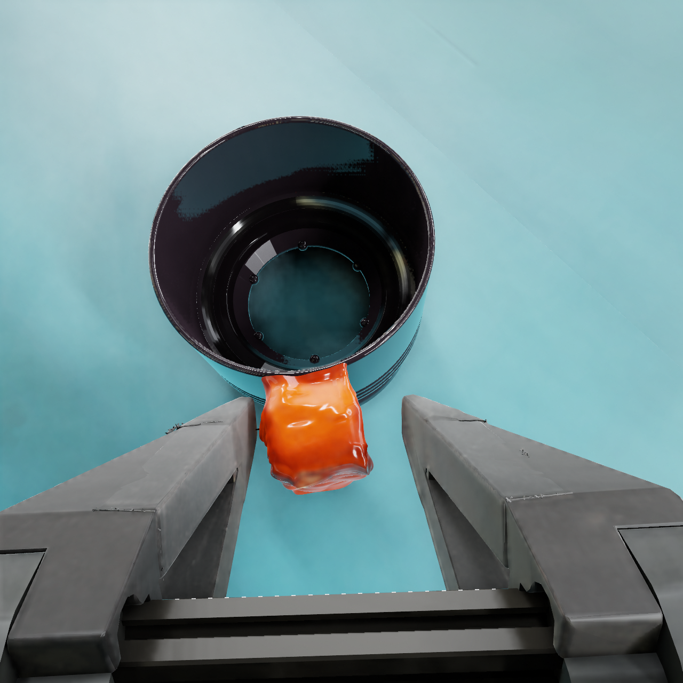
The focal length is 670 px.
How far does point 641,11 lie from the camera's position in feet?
0.872

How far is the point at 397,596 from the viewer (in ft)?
0.295

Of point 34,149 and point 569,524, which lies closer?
point 569,524

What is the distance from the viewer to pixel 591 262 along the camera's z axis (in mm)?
235

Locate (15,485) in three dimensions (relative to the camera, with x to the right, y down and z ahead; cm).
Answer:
(-10.8, 4.8, 22.2)

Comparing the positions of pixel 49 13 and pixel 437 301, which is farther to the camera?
pixel 49 13

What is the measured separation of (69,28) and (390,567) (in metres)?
0.249

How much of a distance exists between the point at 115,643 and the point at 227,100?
22.8cm

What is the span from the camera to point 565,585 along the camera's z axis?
7.9cm

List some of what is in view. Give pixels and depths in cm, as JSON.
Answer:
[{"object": "black container", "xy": [206, 238], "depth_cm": 20.6}]

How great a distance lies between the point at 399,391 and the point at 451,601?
137 mm

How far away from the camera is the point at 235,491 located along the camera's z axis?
0.475 feet

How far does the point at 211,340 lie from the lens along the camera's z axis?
0.201 m

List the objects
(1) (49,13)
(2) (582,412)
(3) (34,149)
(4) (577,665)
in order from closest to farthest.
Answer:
(4) (577,665), (2) (582,412), (3) (34,149), (1) (49,13)

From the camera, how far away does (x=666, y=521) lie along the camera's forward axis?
0.287ft

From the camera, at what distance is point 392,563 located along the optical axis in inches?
8.19

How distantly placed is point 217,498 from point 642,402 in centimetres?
14.6

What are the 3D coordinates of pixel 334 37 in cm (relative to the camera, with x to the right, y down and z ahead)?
(-0.3, -12.3, 27.1)
